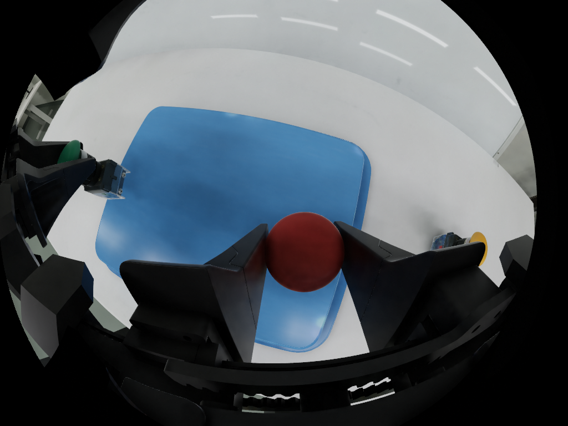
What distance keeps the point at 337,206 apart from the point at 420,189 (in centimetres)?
14.8

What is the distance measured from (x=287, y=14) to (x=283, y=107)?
0.629 feet

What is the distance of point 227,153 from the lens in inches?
7.82

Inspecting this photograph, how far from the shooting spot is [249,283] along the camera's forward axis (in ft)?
0.222

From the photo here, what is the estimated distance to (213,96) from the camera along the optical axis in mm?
257

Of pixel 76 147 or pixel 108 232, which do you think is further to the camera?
pixel 108 232

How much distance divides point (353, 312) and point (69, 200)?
0.536m

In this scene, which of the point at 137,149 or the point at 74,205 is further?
the point at 74,205

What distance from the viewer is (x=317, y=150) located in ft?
0.660

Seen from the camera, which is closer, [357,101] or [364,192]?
[364,192]

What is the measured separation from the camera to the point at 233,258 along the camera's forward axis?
6.7 cm

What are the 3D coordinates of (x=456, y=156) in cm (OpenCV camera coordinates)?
(30.5, -10.1, 24.3)

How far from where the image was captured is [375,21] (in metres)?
0.181

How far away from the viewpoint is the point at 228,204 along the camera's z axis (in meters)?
0.188

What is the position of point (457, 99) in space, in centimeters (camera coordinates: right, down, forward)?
(32.4, -21.2, 21.8)

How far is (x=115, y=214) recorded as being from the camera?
0.600 ft

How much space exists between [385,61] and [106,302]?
60.3 centimetres
